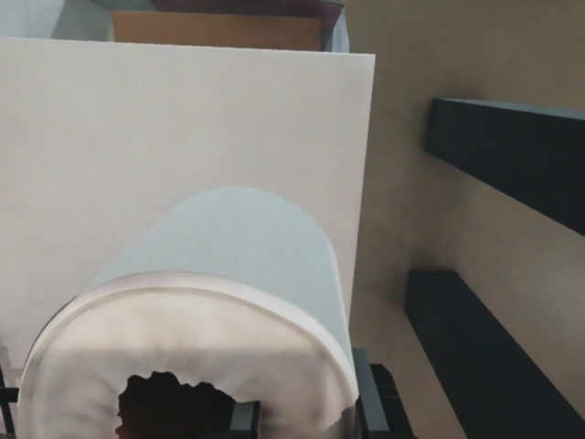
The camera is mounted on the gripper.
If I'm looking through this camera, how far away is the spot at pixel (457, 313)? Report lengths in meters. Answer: about 1.045 meters
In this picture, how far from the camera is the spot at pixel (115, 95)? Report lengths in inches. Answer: about 14.9 inches
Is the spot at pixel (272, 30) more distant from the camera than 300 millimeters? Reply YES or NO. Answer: YES
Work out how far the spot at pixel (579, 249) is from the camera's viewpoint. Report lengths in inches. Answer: about 49.5 inches
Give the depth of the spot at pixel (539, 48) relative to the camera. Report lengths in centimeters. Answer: about 107.8 centimeters
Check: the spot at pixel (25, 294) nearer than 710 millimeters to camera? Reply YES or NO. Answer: YES
